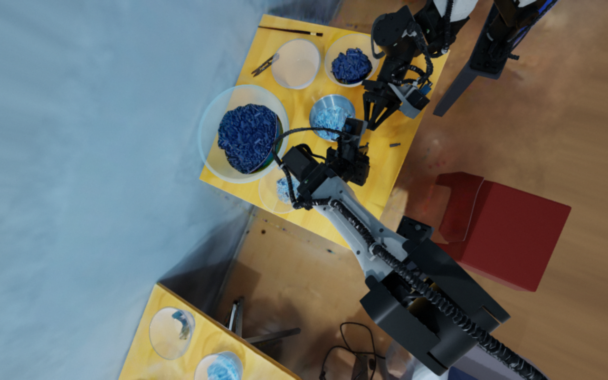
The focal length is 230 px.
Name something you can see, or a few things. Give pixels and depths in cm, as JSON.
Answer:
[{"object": "red plastic stool", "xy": [489, 230], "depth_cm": 77.9}, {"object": "tub", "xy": [162, 324], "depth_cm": 76.4}, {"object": "plastic bowl", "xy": [291, 57], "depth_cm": 72.7}]

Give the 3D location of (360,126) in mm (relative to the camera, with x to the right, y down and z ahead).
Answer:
(113, -127, 470)

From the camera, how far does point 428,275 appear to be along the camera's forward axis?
0.207 metres

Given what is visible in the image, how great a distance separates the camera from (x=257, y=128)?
0.692m

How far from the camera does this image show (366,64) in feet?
2.206

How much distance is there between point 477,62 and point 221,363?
1078 millimetres

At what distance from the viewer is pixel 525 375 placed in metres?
0.165

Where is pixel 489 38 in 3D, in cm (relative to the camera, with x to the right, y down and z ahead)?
(46.1, -37.8, 58.4)

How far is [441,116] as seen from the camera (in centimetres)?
106.0

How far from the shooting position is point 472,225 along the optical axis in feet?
2.633

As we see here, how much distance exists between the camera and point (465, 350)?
8.90 inches

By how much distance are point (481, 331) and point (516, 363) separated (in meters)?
0.028

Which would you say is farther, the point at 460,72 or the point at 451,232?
the point at 451,232

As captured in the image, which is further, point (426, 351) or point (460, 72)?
point (460, 72)

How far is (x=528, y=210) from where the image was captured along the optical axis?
0.756m

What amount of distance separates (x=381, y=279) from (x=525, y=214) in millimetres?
827

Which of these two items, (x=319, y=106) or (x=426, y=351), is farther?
(x=319, y=106)

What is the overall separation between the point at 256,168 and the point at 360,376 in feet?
3.033
